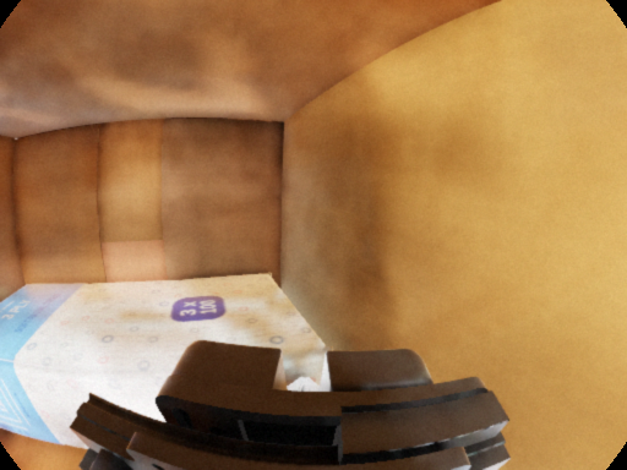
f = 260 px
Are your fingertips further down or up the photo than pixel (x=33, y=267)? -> Down
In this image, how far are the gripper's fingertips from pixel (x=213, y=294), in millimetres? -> 115 millimetres
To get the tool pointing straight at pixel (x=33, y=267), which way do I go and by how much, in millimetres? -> Left 312 millimetres; up 43 millimetres
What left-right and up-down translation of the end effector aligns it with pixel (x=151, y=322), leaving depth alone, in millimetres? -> Left 110 millimetres; up 23 millimetres
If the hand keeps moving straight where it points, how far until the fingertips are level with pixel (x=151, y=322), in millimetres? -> 19 millimetres
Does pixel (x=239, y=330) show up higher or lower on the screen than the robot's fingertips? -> Higher
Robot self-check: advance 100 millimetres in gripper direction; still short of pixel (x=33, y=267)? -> No
